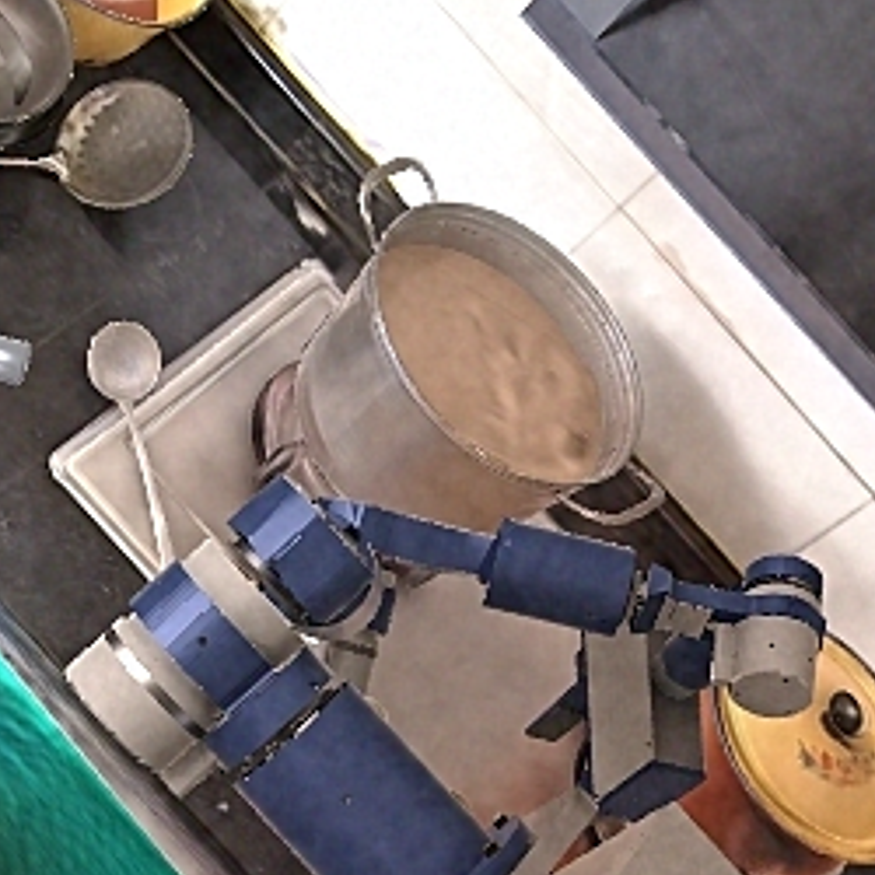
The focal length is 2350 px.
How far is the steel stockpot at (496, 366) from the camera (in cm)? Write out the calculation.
Real size ≈ 26.4 cm
Edge pixels: (333, 310), (643, 417)
Size in pixels = √((643 − 333)² + (417 − 310)²) = 328 px
Distance = focal length × real size / size in pixels = 2350 × 26.4 / 328 = 189.1 cm
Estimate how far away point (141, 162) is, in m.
1.96
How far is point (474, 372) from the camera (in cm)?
185.4
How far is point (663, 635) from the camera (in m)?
1.67
